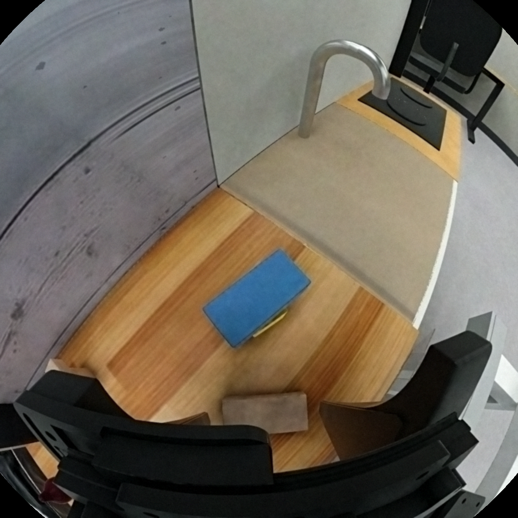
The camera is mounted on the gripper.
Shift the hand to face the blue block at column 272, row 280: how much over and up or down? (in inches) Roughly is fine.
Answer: 0 in to the right and 3 in up
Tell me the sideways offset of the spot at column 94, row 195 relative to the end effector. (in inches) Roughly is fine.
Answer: 4 in to the left
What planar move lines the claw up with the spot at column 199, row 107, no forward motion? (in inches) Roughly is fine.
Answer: 2 in to the left and 8 in up
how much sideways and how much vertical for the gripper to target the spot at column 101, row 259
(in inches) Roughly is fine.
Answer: 5 in to the left and 4 in up
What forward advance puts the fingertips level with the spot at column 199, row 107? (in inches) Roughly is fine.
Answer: 2 in
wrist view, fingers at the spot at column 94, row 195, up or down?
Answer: up
